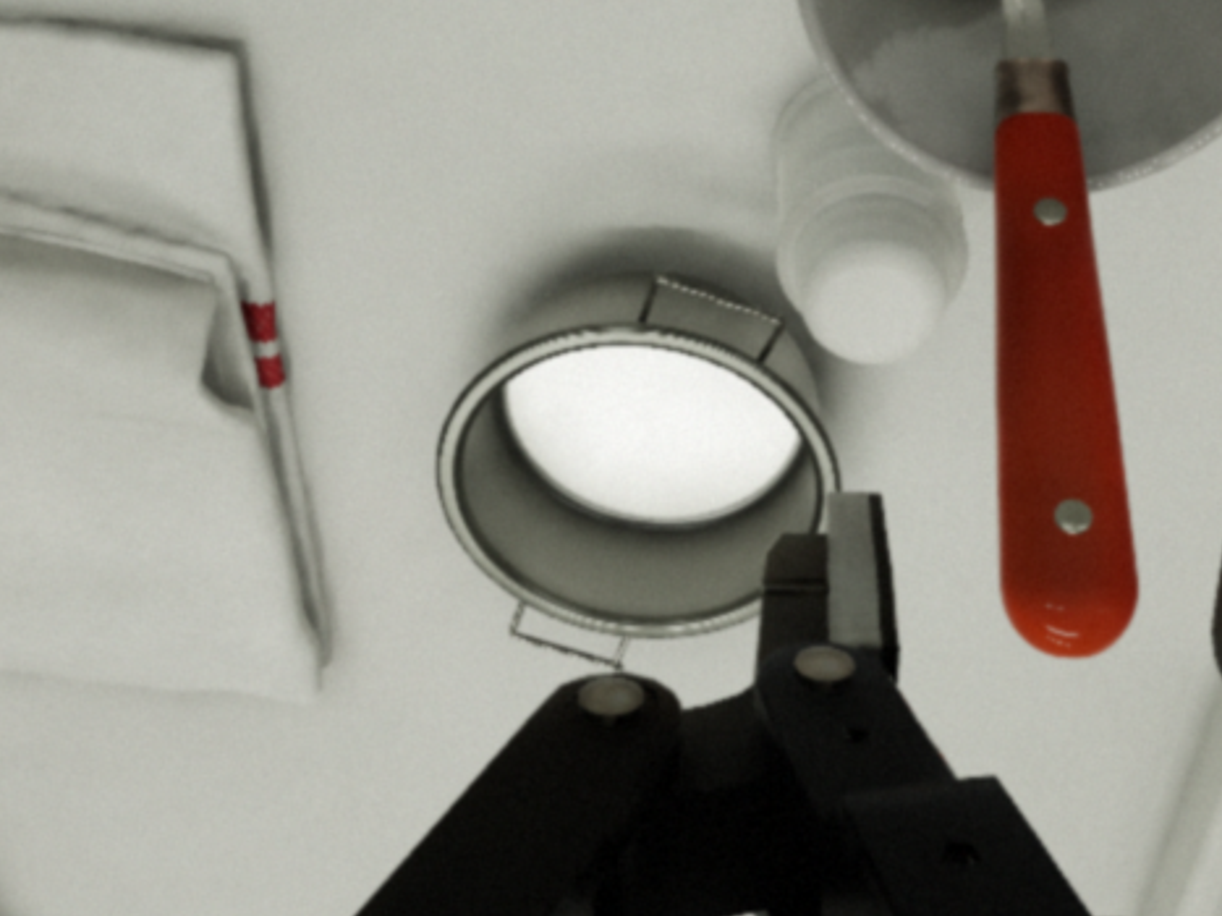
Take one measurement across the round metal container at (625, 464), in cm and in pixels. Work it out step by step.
True size ≈ 9.8 cm
Edges: (455, 533), (816, 388)
Apparent size = √((816 - 455)² + (533 - 388)²) = 389 px
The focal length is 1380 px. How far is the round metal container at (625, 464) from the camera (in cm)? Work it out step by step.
Distance = focal length · true size / apparent size = 1380 · 9.8 / 389 = 34.8 cm
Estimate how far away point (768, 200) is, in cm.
33.5
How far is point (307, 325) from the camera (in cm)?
36.2
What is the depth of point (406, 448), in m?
0.384
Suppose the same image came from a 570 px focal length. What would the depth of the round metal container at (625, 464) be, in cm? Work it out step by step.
Distance = focal length · true size / apparent size = 570 · 9.8 / 389 = 14.4 cm
